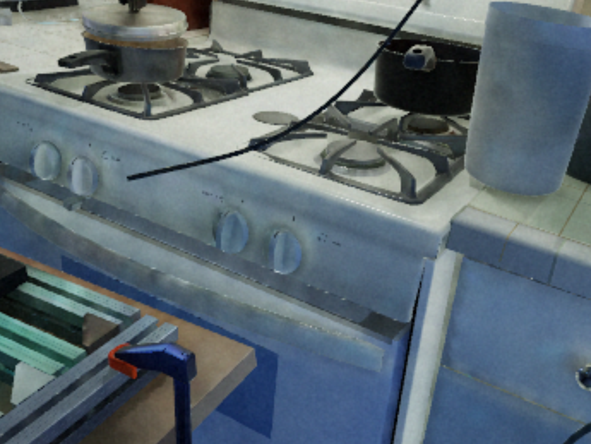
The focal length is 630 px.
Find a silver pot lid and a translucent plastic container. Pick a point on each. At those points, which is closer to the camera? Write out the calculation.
Silver pot lid: pixel (103, 16), depth ≈ 94.1 cm
Translucent plastic container: pixel (523, 69), depth ≈ 68.5 cm
Comparison: 68.5 < 94.1
Answer: translucent plastic container
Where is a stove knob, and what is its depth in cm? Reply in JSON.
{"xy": [47, 165], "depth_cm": 89.3}
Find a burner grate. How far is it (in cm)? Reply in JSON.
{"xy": [393, 138], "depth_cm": 93.6}
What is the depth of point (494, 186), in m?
0.761
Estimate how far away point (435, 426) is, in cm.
84.1
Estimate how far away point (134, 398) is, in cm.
56.5
